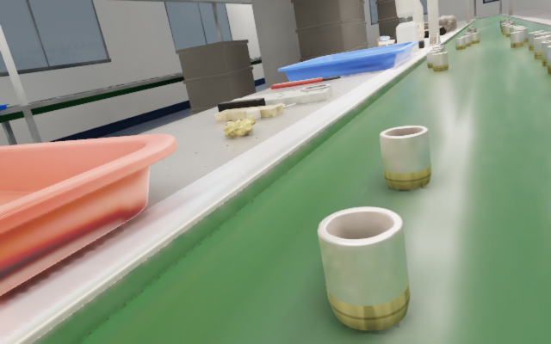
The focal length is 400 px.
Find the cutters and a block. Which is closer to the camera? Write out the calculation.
Cutters: pixel (284, 84), depth ≈ 76.6 cm
Block: pixel (232, 108), depth ≈ 51.3 cm
Depths: 51.3 < 76.6
Closer: block
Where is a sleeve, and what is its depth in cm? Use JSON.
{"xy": [413, 145], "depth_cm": 20.9}
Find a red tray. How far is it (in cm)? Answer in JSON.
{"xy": [87, 202], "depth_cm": 18.0}
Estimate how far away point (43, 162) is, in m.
0.282
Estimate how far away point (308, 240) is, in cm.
18.4
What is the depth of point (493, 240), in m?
0.153
